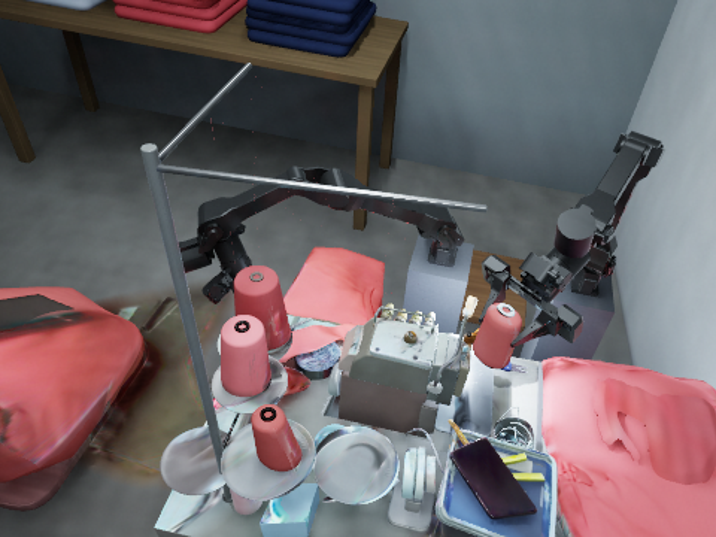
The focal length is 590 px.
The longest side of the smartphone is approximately 14.1 cm.
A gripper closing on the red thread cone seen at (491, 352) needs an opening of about 5.8 cm.
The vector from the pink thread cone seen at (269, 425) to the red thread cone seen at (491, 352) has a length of 35.6 cm.
